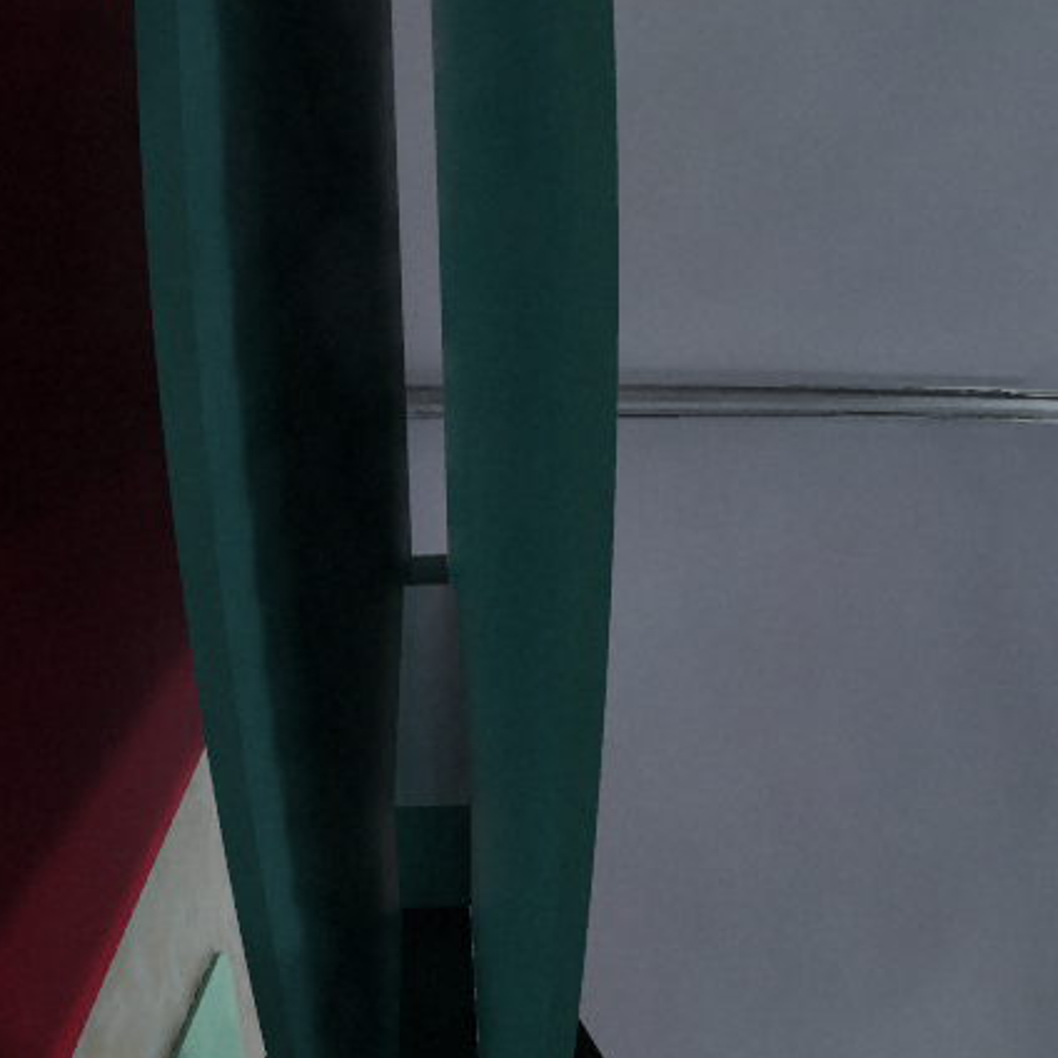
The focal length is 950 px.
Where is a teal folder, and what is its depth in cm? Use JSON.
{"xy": [407, 814], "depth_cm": 16.6}
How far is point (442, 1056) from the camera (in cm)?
14.5
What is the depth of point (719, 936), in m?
0.560
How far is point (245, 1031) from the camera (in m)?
0.330
